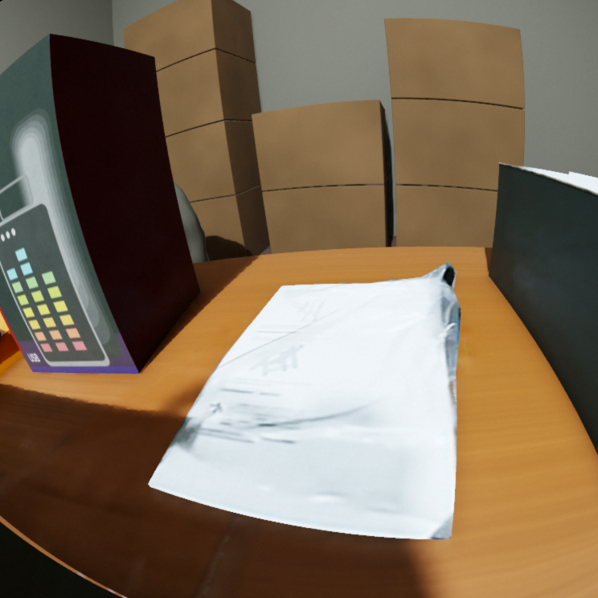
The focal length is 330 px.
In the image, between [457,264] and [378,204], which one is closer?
[457,264]

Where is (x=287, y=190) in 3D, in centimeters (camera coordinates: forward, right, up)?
(154.3, -6.3, 53.7)

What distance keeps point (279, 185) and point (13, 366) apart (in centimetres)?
144.3

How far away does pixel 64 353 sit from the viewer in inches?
8.62

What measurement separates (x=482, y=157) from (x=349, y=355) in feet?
4.682

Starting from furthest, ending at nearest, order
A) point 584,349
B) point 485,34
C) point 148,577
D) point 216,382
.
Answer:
point 485,34 > point 216,382 > point 584,349 > point 148,577

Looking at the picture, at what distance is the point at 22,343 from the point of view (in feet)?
0.734

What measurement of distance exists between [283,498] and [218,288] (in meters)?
0.246

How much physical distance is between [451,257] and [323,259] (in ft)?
0.476

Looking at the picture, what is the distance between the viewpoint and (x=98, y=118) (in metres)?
0.170

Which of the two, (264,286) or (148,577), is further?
(264,286)

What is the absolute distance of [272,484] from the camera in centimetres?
12.3

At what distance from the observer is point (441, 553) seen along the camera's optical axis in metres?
0.085

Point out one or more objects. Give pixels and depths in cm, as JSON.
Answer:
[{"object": "product box", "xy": [31, 157], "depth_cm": 14.5}, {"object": "white crumpled sheet", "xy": [311, 399], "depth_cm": 16.7}]

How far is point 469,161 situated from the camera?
1219 mm

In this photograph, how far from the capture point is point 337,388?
17.1 cm

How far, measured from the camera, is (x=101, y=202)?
18.4cm

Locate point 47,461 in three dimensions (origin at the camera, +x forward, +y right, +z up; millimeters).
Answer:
(145, -164, -94)
